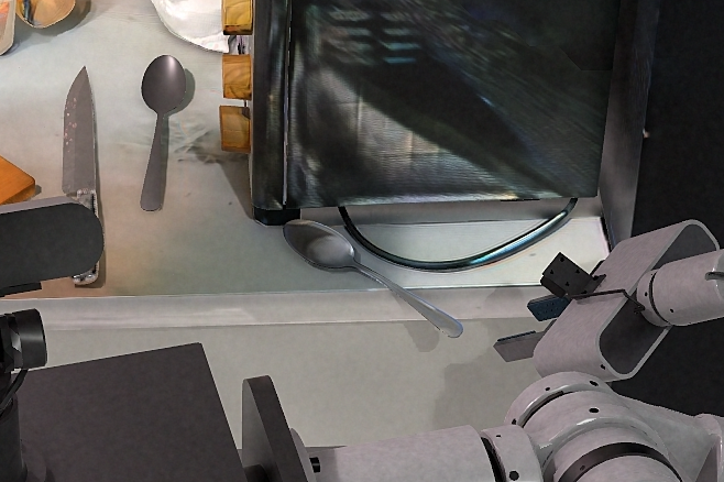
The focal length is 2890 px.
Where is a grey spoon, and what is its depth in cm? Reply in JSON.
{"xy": [339, 250], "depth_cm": 258.4}
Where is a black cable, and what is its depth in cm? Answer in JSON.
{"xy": [421, 265], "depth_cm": 256.8}
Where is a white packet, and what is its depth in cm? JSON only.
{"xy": [190, 6], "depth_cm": 280.6}
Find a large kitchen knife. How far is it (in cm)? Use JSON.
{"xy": [77, 111], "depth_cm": 272.8}
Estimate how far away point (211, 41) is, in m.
2.80
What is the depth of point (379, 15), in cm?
245.6
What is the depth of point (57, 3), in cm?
279.7
